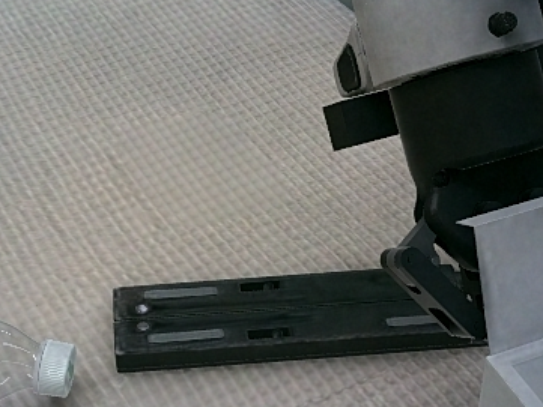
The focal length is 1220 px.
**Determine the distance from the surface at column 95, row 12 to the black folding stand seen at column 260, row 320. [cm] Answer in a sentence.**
The segment joining the surface at column 95, row 12 and the black folding stand seen at column 260, row 320 has a length of 42.6 centimetres.

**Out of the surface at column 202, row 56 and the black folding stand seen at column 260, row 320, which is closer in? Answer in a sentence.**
When the surface at column 202, row 56 and the black folding stand seen at column 260, row 320 are compared by distance to the camera, the closer is the black folding stand seen at column 260, row 320.

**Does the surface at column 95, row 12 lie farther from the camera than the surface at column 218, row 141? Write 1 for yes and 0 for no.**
1

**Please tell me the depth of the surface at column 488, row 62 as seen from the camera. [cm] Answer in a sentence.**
From where the picture was taken, the surface at column 488, row 62 is about 57.7 centimetres away.

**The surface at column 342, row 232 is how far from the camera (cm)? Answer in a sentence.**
From the viewpoint of this photo, the surface at column 342, row 232 is 83.1 centimetres away.

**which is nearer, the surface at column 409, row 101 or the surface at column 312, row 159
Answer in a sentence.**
In the depth comparison of the surface at column 409, row 101 and the surface at column 312, row 159, the closer one is the surface at column 409, row 101.

